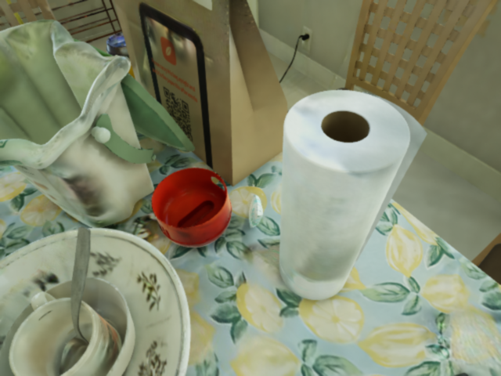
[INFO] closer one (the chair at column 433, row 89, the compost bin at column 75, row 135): the compost bin
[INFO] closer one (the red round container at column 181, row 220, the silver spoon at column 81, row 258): the silver spoon
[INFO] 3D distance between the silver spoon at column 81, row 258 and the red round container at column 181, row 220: 0.206 m
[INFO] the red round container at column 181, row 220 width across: 0.112 m
